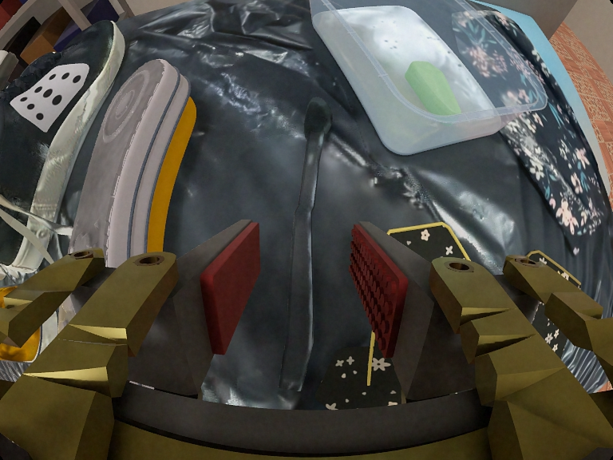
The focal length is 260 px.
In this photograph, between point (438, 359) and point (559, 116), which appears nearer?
point (438, 359)

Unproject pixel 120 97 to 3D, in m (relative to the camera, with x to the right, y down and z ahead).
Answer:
(-0.126, -0.090, 0.131)

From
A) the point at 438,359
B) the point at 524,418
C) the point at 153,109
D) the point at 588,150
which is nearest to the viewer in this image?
the point at 524,418

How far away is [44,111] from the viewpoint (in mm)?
136

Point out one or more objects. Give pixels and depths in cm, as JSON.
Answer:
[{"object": "yellow sneaker", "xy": [134, 224], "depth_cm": 11.5}, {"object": "green soap bar", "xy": [419, 77], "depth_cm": 15.6}, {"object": "black brush", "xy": [298, 363], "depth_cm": 13.1}]

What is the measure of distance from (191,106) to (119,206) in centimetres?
8.5

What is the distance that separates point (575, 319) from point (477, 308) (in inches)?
0.68

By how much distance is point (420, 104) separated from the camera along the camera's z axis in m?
0.165

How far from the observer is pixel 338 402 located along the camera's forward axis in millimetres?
129

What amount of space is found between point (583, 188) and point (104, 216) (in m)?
0.375

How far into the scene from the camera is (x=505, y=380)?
0.051ft

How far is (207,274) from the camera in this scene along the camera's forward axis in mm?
52

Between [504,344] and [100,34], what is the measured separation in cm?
37.8

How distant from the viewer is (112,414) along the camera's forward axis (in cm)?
1.4

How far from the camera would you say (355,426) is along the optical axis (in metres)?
0.018

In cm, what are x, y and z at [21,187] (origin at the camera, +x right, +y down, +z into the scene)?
(-24.4, -3.7, 12.6)

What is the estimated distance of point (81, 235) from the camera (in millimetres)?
107

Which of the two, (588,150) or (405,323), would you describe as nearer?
(405,323)
